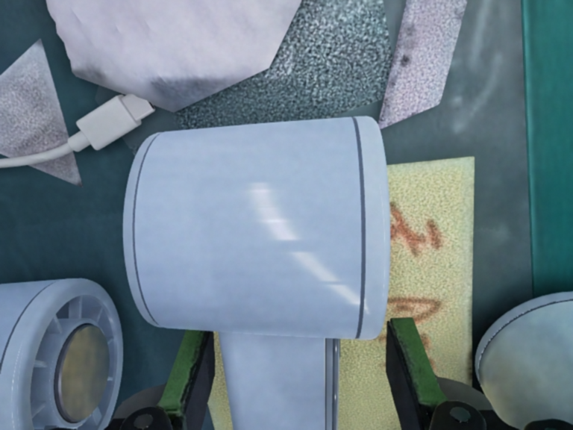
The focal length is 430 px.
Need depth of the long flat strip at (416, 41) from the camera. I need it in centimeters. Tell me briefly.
Close to 12.8 cm.
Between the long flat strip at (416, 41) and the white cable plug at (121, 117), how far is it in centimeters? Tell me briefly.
Roughly 9.1 cm.
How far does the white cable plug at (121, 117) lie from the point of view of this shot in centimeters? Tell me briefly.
Estimated at 13.4 cm.
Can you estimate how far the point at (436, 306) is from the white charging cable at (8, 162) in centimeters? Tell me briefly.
Roughly 15.7 cm.
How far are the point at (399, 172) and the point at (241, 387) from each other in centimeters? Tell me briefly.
8.5 cm
